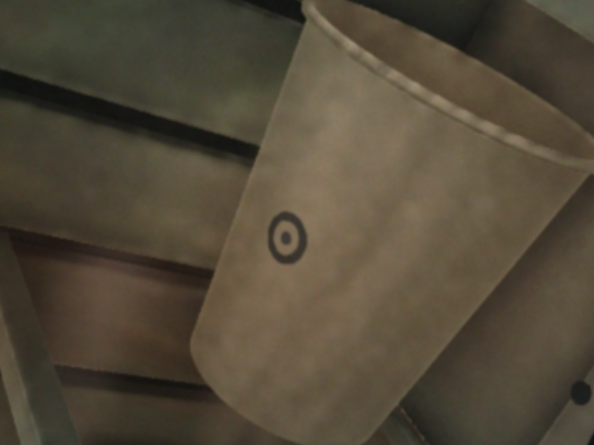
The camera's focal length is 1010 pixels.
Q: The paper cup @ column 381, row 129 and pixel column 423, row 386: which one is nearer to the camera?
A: paper cup @ column 381, row 129
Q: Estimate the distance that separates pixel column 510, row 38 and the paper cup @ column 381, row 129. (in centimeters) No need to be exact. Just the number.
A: 9
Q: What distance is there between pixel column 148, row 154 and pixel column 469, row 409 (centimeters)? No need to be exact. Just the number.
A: 10
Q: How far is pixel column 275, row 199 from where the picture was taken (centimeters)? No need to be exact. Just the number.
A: 21
